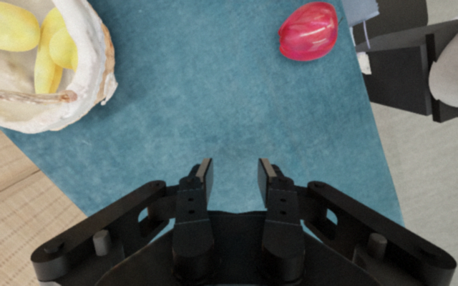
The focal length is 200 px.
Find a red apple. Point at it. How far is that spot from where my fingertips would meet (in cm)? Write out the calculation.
Where the fingertips would meet: pixel (235, 172), depth ≈ 15.4 cm
Red apple: pixel (303, 38), depth ≈ 28.8 cm
Forward = object depth − fingertip depth = 28.8 − 15.4 = 13.4 cm
Right of the fingertips ≈ 10.3 cm
Down from the fingertips ≈ -17.5 cm
Distance = √(forward² + right² + down²) = √(13.4² + 10.3² + (-17.5)²) = 24.3 cm
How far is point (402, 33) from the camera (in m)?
0.50
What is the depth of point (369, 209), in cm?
8.6
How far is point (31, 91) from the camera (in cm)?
34.8
